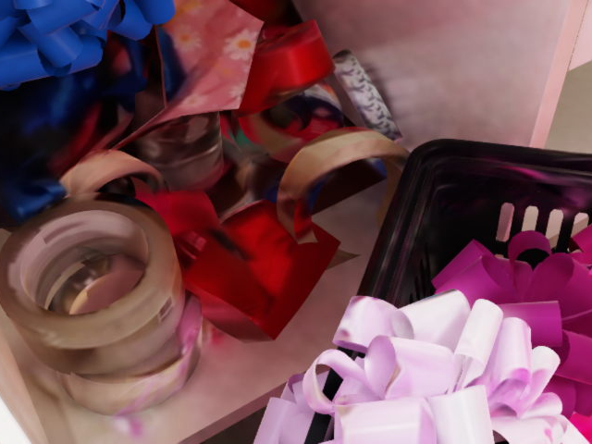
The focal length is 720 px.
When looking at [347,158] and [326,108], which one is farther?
[326,108]

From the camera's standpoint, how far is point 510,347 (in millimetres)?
294

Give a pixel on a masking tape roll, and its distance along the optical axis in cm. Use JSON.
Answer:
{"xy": [330, 155], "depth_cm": 50.2}

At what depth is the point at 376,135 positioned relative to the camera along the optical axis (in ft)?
1.717

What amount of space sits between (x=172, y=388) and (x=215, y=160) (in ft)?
0.630

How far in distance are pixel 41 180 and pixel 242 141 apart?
0.597 ft

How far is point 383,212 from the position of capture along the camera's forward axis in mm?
578

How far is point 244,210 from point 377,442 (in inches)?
12.28

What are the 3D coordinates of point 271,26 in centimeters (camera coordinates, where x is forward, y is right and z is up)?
(63.0, -2.1, 17.1)

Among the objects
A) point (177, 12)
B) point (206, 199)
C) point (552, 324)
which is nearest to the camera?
point (552, 324)

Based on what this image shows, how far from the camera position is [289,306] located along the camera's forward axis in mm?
482

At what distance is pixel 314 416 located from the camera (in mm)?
327

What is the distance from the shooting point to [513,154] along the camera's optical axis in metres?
0.448

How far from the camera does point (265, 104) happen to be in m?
0.545

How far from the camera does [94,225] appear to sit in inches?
18.67

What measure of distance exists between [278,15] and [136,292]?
0.321m

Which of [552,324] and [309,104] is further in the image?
[309,104]

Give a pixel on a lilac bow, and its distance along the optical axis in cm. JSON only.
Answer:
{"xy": [423, 360], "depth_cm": 28.6}

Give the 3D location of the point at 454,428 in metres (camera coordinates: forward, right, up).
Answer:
(0.268, 0.059, -0.077)
